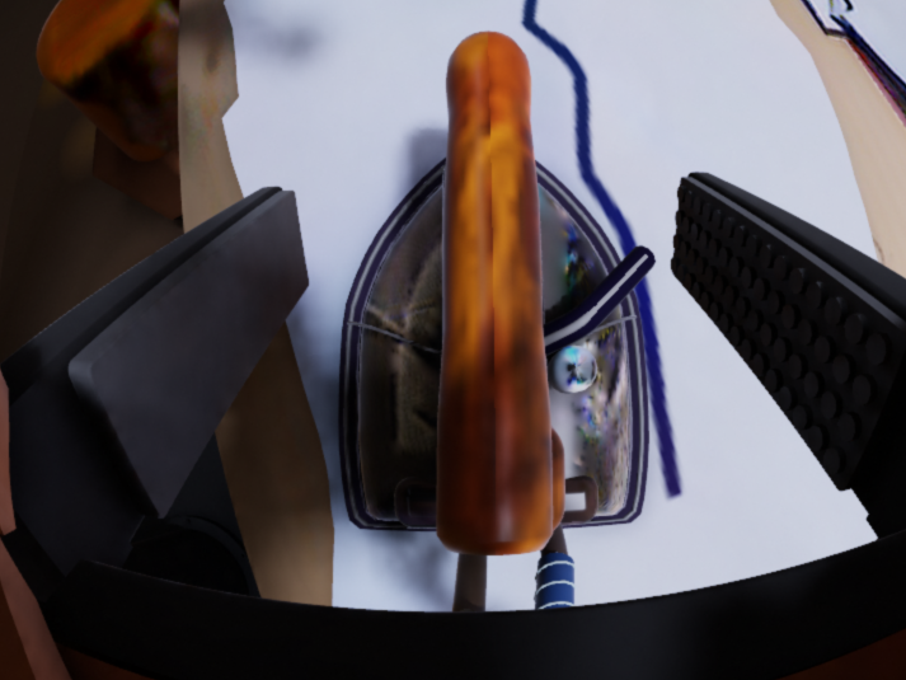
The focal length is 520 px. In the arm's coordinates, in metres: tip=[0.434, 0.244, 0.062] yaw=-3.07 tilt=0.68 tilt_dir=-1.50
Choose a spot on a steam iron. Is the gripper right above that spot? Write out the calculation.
Steam iron: pixel (477, 323)
Going straight down, the gripper lands at: (486, 256)
Offset right in the image ~ -0.003 m
Offset up in the image ~ -0.018 m
Image right, in the arm's axes = (cos(yaw), sin(yaw)) = (cos(-3.07), sin(-3.07)) = (-0.997, -0.072)
Image up, in the arm's axes = (-sin(yaw), cos(yaw)) = (0.072, -0.997)
Move = offset right * image right + offset up * image up = -0.003 * (-0.997, -0.072) + (-0.018) * (0.072, -0.997) = (0.002, 0.018) m
New position = tip + move = (0.434, 0.244) + (0.002, 0.018) = (0.436, 0.262) m
Length of the move = sqrt(0.002**2 + 0.018**2) = 0.018 m
Lined up (within 0.02 m)? 0.018 < 0.02, so yes
